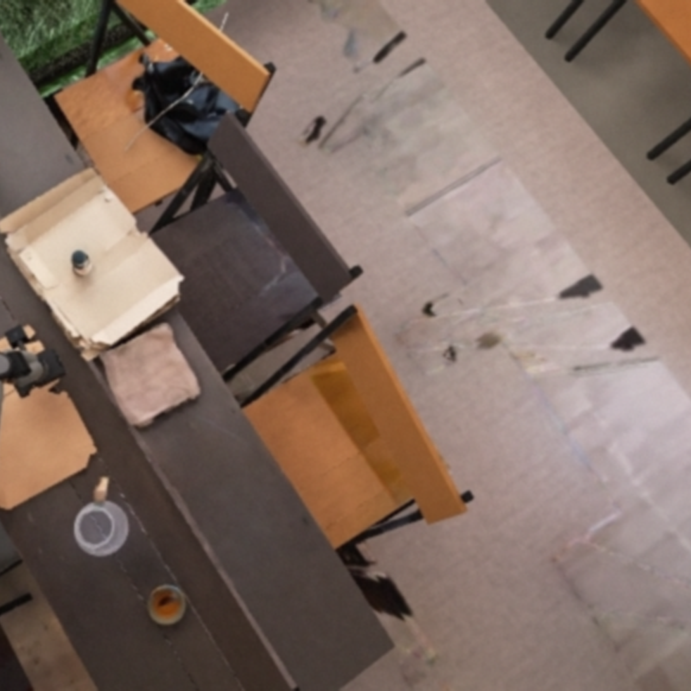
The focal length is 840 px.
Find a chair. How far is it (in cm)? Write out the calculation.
Location: (337, 432)
Opposite edges: (297, 352), (402, 526)
Span in the image = √((402 - 297)² + (526 - 352)²) = 203 px
Physical span ≈ 48.2 cm
Distance from the camera = focal length × physical span / span in the image = 840 × 48.2 / 203 = 199.4 cm
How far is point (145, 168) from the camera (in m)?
2.32
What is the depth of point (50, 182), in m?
2.04
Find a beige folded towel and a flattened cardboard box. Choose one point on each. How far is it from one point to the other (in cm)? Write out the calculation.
Beige folded towel: pixel (149, 393), depth ≈ 192.2 cm
Flattened cardboard box: pixel (11, 223), depth ≈ 198.0 cm
Difference across the image ≈ 52.0 cm
Depth difference = 198.0 - 192.2 = 5.8 cm
Distance = √(difference across the image² + depth difference²) = √(52.0² + 5.8²) = 52.3 cm
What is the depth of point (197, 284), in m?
2.27
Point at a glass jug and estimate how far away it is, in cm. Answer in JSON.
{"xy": [94, 538], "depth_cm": 186.7}
